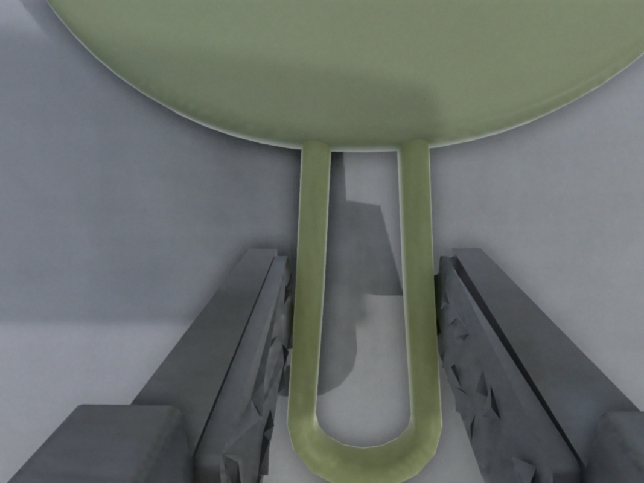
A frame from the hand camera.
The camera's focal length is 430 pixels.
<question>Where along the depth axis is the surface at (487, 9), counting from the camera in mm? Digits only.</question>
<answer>58</answer>
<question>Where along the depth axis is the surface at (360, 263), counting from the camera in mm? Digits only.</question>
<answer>83</answer>
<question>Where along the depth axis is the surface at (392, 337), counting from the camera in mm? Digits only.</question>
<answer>83</answer>
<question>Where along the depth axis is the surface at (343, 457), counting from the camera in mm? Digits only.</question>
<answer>66</answer>
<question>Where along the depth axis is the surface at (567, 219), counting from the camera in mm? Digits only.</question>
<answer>80</answer>
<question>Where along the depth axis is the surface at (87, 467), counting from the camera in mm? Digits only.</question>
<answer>24</answer>
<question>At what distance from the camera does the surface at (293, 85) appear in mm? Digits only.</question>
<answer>60</answer>
